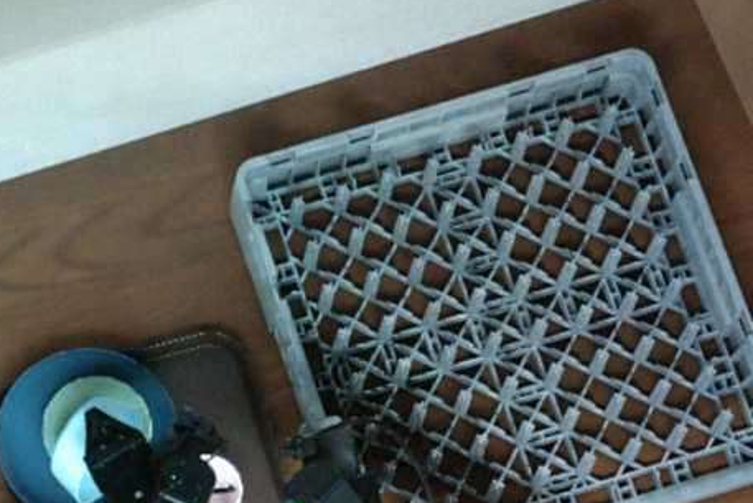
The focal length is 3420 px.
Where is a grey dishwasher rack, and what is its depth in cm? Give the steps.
Pixel: (486, 116)
Edge pixels: (291, 385), (725, 252)
Span in the image = √((725 − 291)² + (385 − 252)²) = 454 px
Real span ≈ 51.4 cm
Distance from the camera = focal length × real span / span in the image = 3420 × 51.4 / 454 = 387.2 cm
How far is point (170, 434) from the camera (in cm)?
354.7
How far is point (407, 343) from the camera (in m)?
3.830
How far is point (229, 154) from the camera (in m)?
3.895
